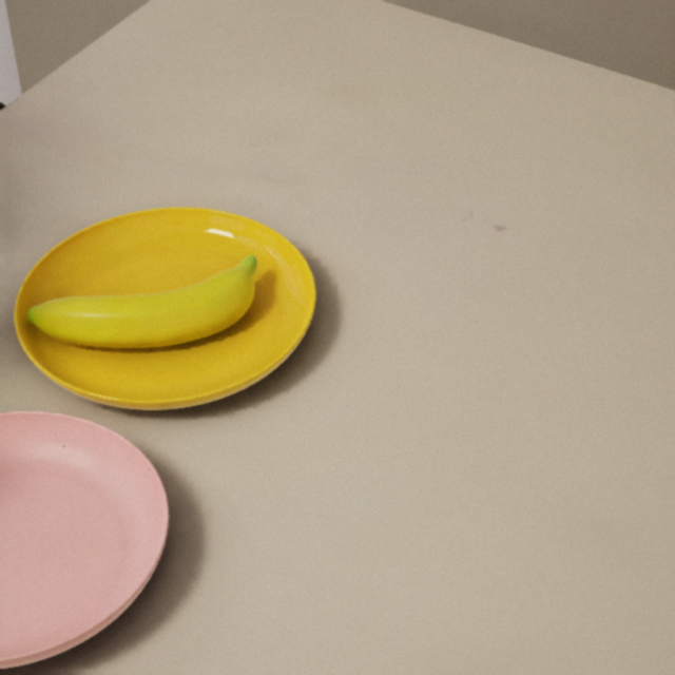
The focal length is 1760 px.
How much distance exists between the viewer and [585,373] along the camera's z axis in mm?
1123

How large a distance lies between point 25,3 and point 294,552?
4.338 ft

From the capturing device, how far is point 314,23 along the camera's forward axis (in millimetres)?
1451

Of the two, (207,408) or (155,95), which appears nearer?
(207,408)

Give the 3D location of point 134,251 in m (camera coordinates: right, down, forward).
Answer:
(-0.141, -0.060, 1.222)

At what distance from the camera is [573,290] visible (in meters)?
1.19

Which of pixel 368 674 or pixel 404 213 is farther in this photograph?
pixel 404 213

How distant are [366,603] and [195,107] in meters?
0.52

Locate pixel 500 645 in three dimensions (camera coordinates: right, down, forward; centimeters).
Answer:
(8.9, 16.9, 96.2)

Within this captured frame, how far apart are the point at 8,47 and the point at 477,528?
1468 millimetres

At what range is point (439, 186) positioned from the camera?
127.8cm

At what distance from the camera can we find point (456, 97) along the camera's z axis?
4.471ft

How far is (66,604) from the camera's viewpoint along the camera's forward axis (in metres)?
0.99

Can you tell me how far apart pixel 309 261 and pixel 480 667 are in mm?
366

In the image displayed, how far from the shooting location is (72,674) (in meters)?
0.96

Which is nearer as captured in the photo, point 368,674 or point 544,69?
point 368,674

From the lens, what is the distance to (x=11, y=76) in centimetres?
234.4

